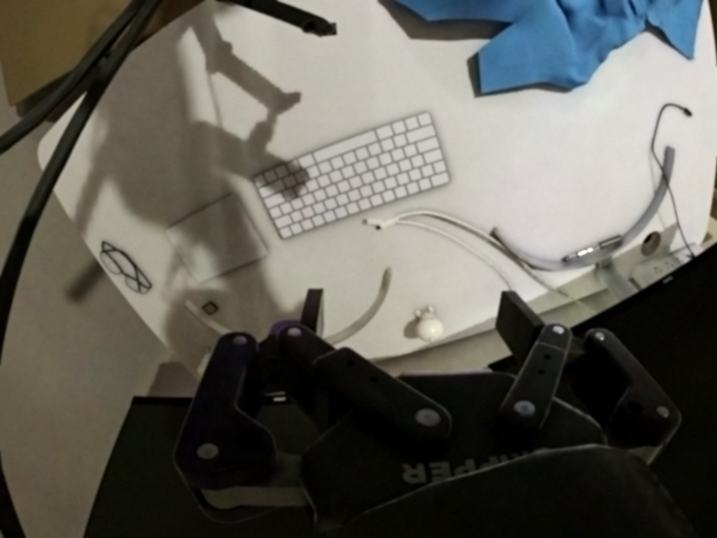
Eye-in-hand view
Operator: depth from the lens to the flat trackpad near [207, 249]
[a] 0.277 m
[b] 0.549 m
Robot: [b]
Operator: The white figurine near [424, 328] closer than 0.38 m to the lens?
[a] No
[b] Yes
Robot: [a]
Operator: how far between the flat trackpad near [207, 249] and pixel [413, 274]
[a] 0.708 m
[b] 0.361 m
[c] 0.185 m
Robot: [b]
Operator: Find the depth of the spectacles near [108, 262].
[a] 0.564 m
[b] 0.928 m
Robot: [a]
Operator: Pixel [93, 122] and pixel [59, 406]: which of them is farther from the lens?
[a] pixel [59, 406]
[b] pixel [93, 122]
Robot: [a]
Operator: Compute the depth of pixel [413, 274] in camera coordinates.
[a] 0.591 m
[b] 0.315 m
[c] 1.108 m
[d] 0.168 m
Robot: [a]
